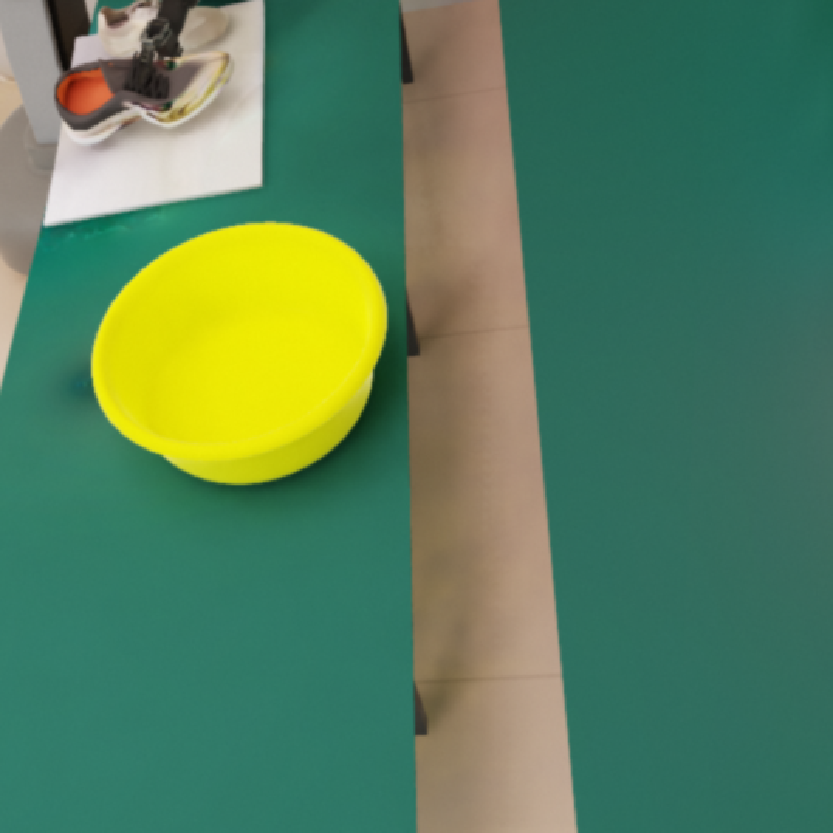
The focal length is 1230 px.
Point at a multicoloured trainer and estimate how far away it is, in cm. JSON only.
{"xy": [85, 95], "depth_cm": 207.9}
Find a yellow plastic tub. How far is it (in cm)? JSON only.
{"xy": [229, 329], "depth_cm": 179.6}
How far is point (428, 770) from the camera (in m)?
2.08
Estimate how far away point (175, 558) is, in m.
1.57
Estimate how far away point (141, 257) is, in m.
1.94
